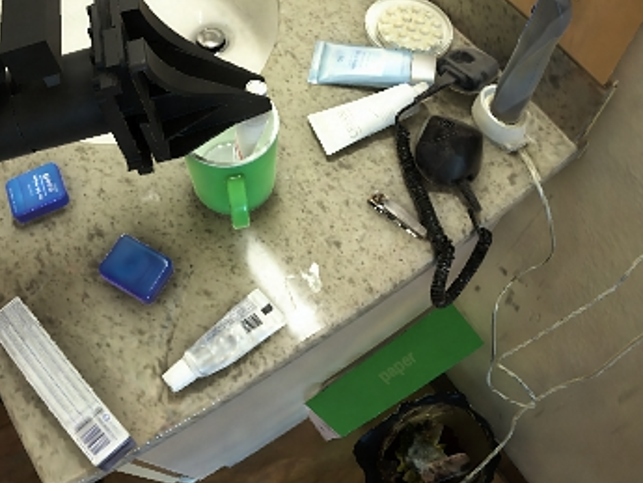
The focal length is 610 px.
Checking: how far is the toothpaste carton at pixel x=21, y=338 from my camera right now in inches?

16.4 in

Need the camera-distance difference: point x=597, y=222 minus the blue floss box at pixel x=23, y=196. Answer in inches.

5.4 in

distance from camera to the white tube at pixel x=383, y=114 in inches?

20.8 in

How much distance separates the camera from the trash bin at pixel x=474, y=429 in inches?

42.8 in

